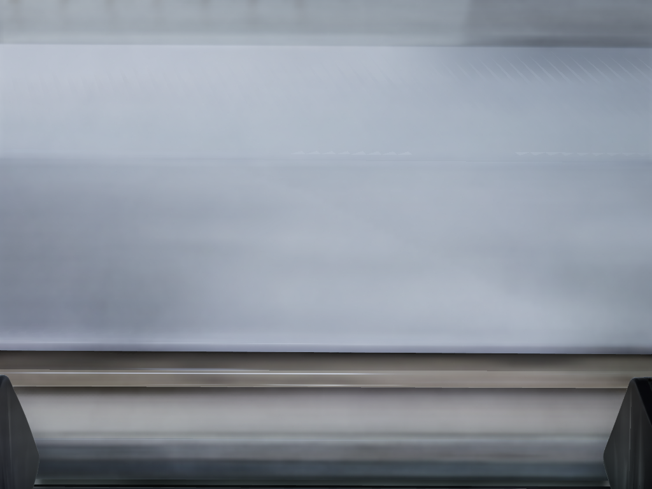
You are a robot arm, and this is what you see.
Operator question: is the surface at 533,141 on the right of the gripper?
yes

Should you shift left or right to be lined up with the surface at 547,141?
right

aligned with the surface at 276,335 within 1.2 cm?
no

Along the gripper's pointing direction, would the surface at 533,141 lie beyond a 4.1 cm advance?
yes

